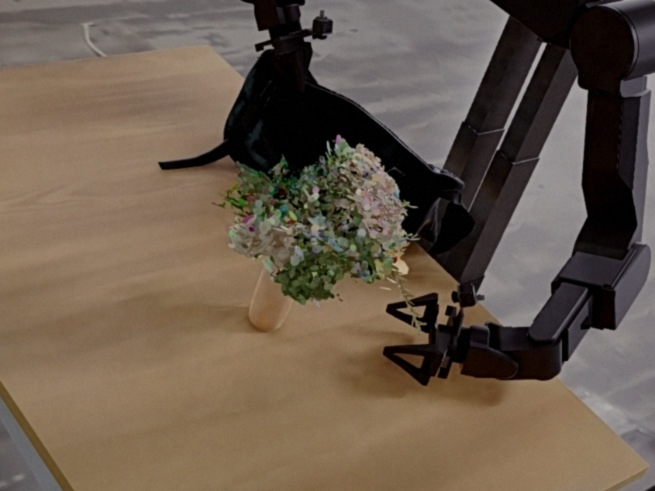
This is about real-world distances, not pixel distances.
**Distance, point (514, 133) to point (322, 186)? Round it. Use a full sentence.**
The real-world distance between point (514, 133) and point (322, 186) is approximately 2 feet.

**does point (514, 133) sit closer to the lens than point (323, 248) does
(Y/N)**
N

**Identify the one closer to the camera: point (625, 196) or point (305, 287). Use a full sentence.**
Comparing point (625, 196) and point (305, 287), the smaller distance from the camera belongs to point (305, 287).

**Does point (366, 276) appear closer to the camera than point (435, 324) in this picture? (Y/N)**
Y

**I need to know if point (322, 186) is closer than 3.4 feet to the camera. (Y/N)**
N

**Distance between point (305, 287) and point (435, 324) please
Round it. Use a full sentence.**
The actual distance between point (305, 287) and point (435, 324) is close to 1 foot.

**Checking: how far is point (625, 196) from point (323, 248)? Round it. Use a full sentence.**
A straight line from point (625, 196) to point (323, 248) would be 2 feet long.

